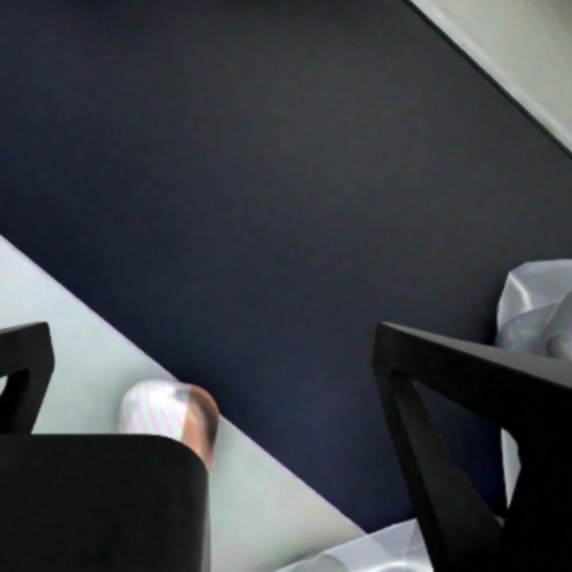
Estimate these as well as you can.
Give the lateral move that would center the gripper on the point at <157, 18>. [inches] Leave out the unit. Use signs: + is right. -1.2
How deep is the point at <222, 106> relative to the fingertips, in the gripper's pointing direction in inches? Leave out the unit. 4.4
Determine if the end effector, advanced 3 inches along its pointing direction, would still be short of the point at <157, 18>. Yep
